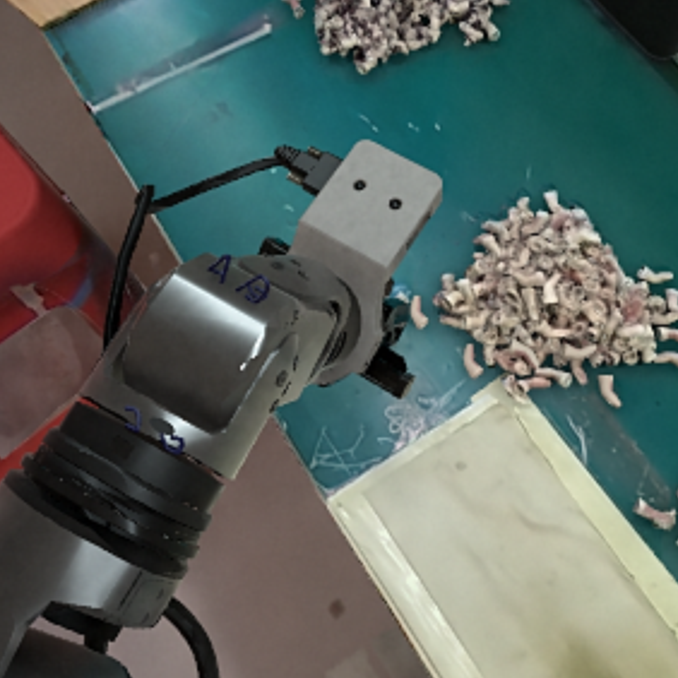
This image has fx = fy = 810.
> In this picture, how far from the camera is point (x=421, y=563)?
18.3 in
> From the viewpoint of this shot, is point (x=400, y=575) under 8 in away?
no
> How far off is point (x=236, y=316) from whoever took this picture?
10.5 in
